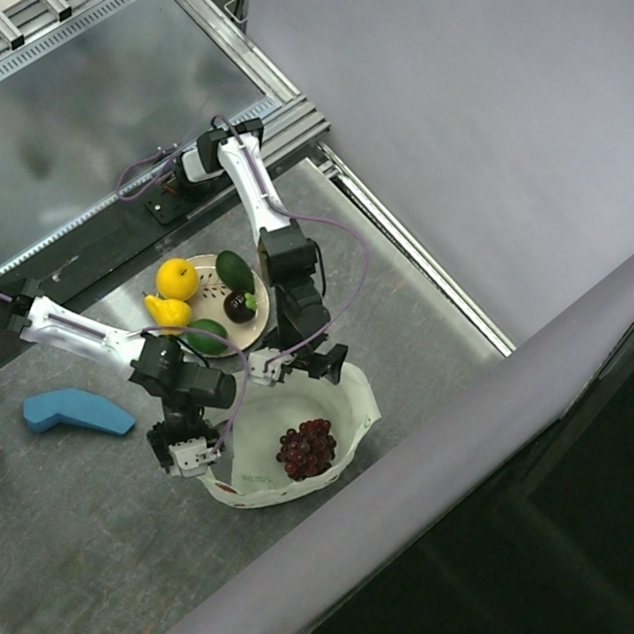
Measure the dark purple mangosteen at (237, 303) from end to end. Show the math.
Physical span ≈ 6.2 cm
Edge pixels: (228, 294), (252, 318)
Span in pixels = √((252 − 228)² + (318 − 294)²) = 34 px
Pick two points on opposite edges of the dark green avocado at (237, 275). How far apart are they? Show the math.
Physical span ≈ 9.9 cm
Edge pixels: (217, 255), (255, 293)
Span in pixels = √((255 − 217)² + (293 − 255)²) = 54 px
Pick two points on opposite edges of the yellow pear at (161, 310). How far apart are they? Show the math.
Physical span ≈ 8.3 cm
Edge pixels: (146, 307), (190, 318)
Span in pixels = √((190 − 146)² + (318 − 307)²) = 45 px
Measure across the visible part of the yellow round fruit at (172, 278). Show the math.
Physical span ≈ 7.7 cm
Edge pixels: (156, 276), (198, 282)
Span in pixels = √((198 − 156)² + (282 − 276)²) = 42 px
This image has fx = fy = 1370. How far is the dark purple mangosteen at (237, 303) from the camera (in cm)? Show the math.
Distance = focal length × physical span / span in pixels = 1370 × 6.2 / 34 = 249.8 cm
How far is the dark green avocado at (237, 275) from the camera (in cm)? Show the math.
Distance = focal length × physical span / span in pixels = 1370 × 9.9 / 54 = 251.2 cm
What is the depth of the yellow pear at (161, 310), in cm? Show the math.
Distance = focal length × physical span / span in pixels = 1370 × 8.3 / 45 = 252.7 cm
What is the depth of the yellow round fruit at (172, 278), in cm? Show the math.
Distance = focal length × physical span / span in pixels = 1370 × 7.7 / 42 = 251.2 cm
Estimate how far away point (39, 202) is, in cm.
259.9
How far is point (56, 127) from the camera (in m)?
2.672
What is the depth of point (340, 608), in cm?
311.1
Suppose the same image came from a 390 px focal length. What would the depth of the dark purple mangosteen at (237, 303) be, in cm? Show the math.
Distance = focal length × physical span / span in pixels = 390 × 6.2 / 34 = 71.1 cm
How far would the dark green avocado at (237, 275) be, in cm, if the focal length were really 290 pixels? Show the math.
Distance = focal length × physical span / span in pixels = 290 × 9.9 / 54 = 53.2 cm
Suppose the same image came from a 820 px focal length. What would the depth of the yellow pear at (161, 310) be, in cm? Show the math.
Distance = focal length × physical span / span in pixels = 820 × 8.3 / 45 = 151.2 cm
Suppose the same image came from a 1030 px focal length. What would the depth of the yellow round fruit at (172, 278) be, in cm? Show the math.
Distance = focal length × physical span / span in pixels = 1030 × 7.7 / 42 = 188.8 cm
